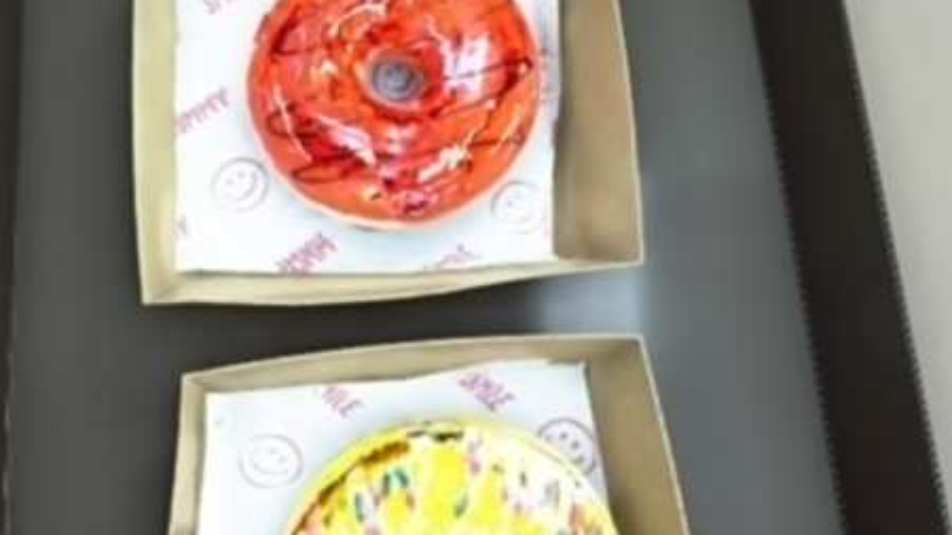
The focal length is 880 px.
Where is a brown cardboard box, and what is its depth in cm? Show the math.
Position in the image: (593, 28)
Edge pixels: (133, 98), (625, 63)
Size in the image = sqrt((625 - 133)^2 + (98 - 63)^2) = 493 px
Actual size: about 15.2 cm
Distance = focal length * actual size / size in the image = 880 * 15.2 / 493 = 27.1 cm
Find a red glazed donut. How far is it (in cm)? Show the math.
Position in the image: (356, 26)
Edge pixels: (245, 82), (541, 82)
Size in the image = 541 - 245 = 296 px
Actual size: about 9.0 cm
Distance = focal length * actual size / size in the image = 880 * 9.0 / 296 = 26.8 cm
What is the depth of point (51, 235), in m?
0.29
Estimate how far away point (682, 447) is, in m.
0.27
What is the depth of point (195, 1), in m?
0.30
